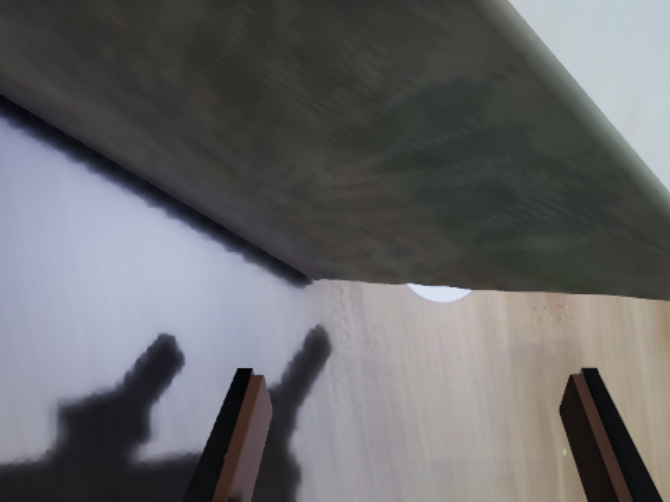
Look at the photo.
Query: Sighting down the gripper, is the surface at 215,318 within 50mm of that line?
Result: No
Query: What's the left-right separation from the fingertips to the surface at 55,391 in mm? Just the number. Use signs: + is right.
Result: -136
Query: What's the remaining forward stroke to the surface at 521,378 in mm? Just the number.
Result: 131
